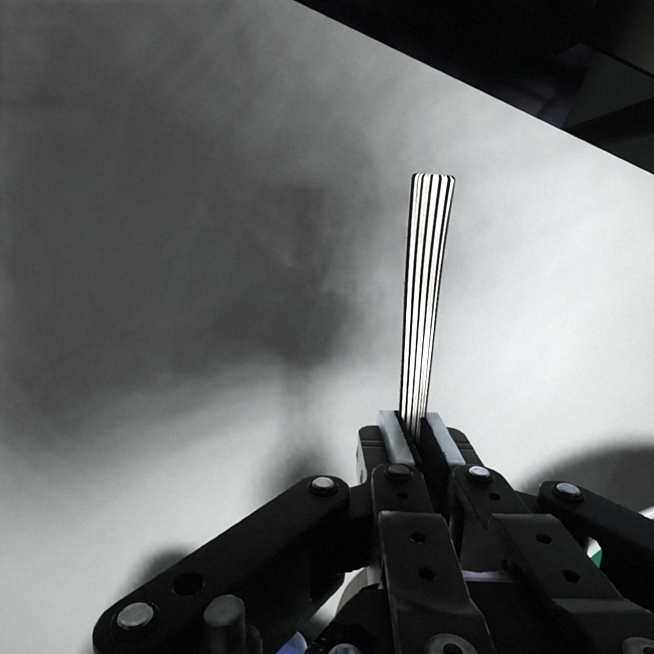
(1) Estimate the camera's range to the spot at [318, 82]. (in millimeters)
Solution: approx. 212 mm
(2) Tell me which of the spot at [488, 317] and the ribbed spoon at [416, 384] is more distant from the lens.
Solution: the spot at [488, 317]
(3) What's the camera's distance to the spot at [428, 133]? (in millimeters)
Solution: approx. 218 mm
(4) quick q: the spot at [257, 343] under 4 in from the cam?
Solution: no
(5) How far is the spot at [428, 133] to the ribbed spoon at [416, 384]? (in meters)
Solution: approx. 0.120 m
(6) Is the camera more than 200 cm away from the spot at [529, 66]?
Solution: no
